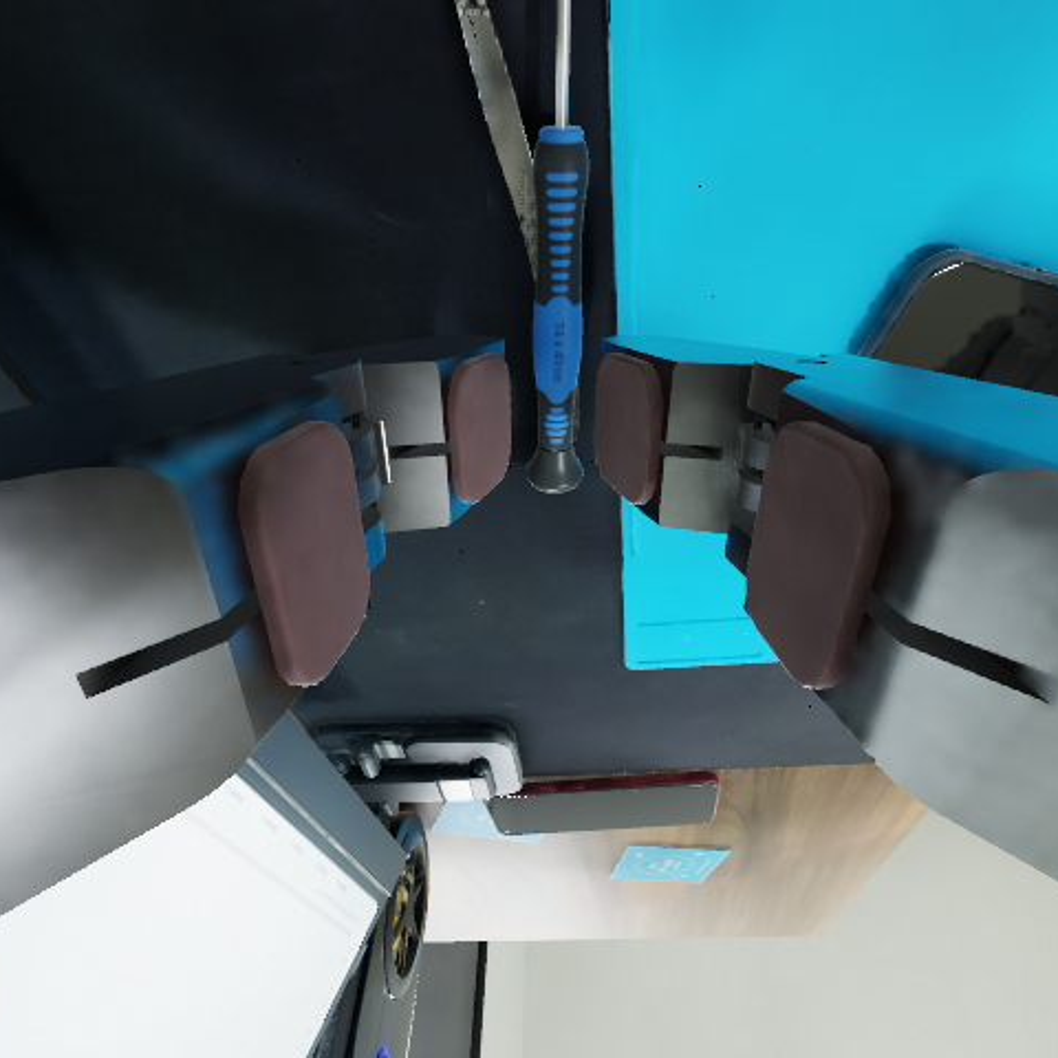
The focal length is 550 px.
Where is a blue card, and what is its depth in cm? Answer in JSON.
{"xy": [646, 862], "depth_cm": 49.2}
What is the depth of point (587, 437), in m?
0.191
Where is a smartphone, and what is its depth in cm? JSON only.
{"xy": [633, 796], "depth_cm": 37.6}
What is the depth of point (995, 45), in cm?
12.0
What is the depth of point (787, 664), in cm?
6.9
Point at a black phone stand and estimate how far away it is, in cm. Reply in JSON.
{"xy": [441, 752], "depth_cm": 32.2}
